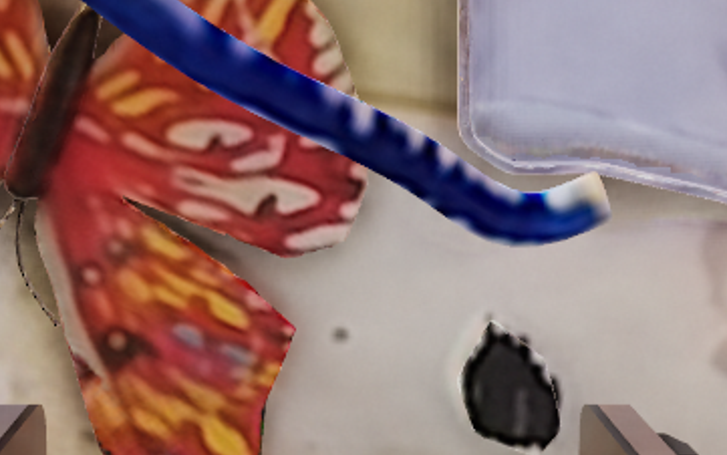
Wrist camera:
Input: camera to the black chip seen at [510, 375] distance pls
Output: The distance between the lens and the black chip seen at [510, 375] is 26.4 cm.
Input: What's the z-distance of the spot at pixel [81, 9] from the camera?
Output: Looking through the camera, the spot at pixel [81, 9] is about 24.7 cm away.
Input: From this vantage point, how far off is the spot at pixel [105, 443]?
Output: Along the camera's viewing axis, the spot at pixel [105, 443] is 26.9 cm out.
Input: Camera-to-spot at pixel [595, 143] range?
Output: From the look of it, the spot at pixel [595, 143] is 25.5 cm from the camera.
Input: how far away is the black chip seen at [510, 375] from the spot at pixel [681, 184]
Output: A string stretched from the spot at pixel [681, 184] to the black chip seen at [510, 375] would measure 5.7 cm.
